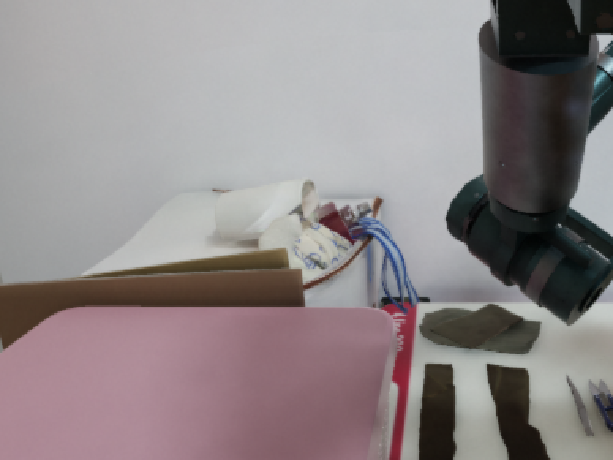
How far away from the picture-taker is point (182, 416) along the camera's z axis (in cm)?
34.1

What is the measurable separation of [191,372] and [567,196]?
0.291 m

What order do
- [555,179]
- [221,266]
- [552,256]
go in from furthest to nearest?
[221,266], [552,256], [555,179]

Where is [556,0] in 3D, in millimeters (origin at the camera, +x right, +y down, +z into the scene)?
(116, -113, 234)

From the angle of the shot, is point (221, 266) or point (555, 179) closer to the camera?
point (555, 179)

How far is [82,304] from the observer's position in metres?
0.579

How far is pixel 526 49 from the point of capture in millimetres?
261

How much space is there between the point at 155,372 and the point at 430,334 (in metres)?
0.582

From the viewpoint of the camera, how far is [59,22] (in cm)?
108.5

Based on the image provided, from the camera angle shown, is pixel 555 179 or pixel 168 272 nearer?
pixel 555 179

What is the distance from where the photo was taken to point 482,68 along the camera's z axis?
0.286 meters

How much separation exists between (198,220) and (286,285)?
44.0cm

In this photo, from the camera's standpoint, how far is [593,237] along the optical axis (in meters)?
0.397

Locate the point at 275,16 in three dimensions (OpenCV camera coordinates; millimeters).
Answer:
(-60, -394, 981)

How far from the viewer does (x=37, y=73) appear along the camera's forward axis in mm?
1131

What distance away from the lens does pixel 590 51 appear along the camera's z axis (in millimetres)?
257

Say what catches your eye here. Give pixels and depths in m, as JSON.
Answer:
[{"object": "pink lidded basket", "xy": [133, 399], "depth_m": 0.367}]

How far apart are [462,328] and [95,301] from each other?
58.9 cm
